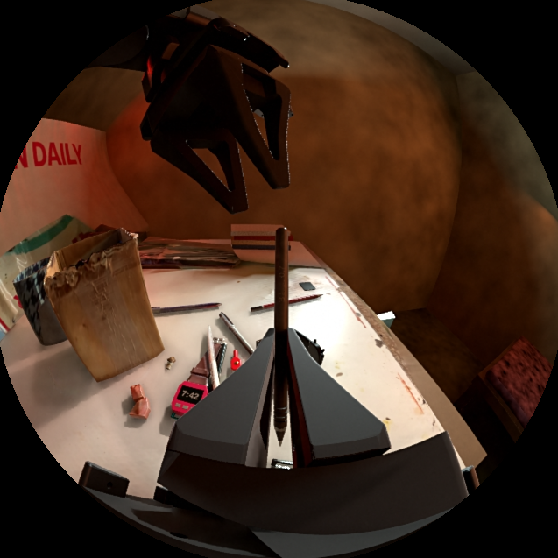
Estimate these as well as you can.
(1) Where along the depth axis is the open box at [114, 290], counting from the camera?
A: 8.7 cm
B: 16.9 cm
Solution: B: 16.9 cm
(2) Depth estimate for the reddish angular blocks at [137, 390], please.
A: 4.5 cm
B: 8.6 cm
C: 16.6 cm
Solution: C: 16.6 cm
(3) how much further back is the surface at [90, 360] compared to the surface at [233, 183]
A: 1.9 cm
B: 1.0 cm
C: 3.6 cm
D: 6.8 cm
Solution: C: 3.6 cm
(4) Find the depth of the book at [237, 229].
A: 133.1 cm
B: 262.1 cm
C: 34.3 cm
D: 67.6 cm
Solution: D: 67.6 cm
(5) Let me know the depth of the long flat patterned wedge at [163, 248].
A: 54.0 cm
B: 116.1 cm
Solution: A: 54.0 cm
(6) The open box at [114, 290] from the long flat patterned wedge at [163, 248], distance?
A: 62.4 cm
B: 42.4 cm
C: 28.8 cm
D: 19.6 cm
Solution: B: 42.4 cm
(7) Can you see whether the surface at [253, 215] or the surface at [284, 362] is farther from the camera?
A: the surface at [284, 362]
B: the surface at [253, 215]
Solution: B: the surface at [253, 215]
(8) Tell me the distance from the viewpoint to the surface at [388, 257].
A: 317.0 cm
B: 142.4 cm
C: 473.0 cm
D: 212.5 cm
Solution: B: 142.4 cm
